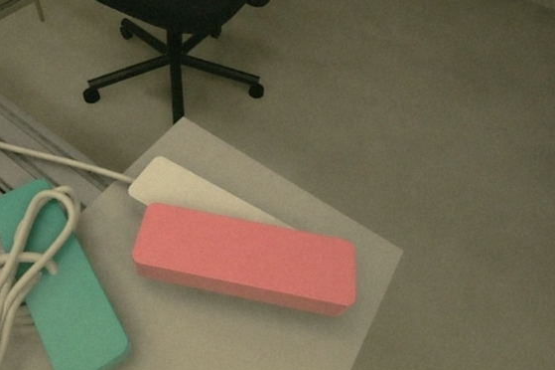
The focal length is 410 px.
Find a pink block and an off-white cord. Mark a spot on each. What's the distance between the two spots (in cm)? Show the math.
Pink block: at (211, 246), depth ≈ 30.7 cm
Off-white cord: at (18, 150), depth ≈ 41.1 cm
Difference in the image plane ≈ 20.6 cm
Depth difference = 41.1 - 30.7 = 10.4 cm
Straight-line distance = √(difference in the image plane² + depth difference²) = √(20.6² + 10.4²) = 23.1 cm
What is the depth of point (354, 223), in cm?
39.7
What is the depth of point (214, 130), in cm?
143.4
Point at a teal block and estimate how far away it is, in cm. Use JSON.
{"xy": [89, 344], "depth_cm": 28.7}
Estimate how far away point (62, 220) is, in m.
0.338
